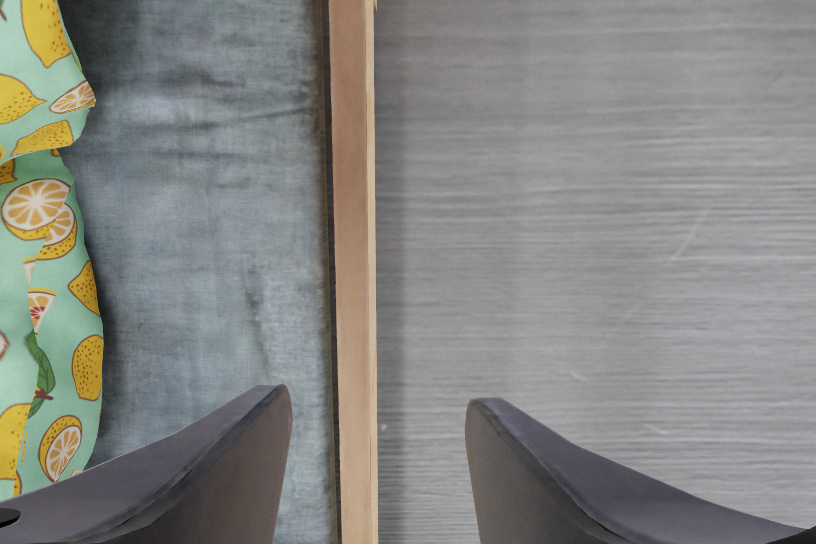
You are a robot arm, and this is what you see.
Compared with the fingertips, the surface at <507, 64> sits off to the side by 5.2 cm to the right.
To line the gripper up with the surface at <361, 216>, it needs to move 0.5 cm to the left.
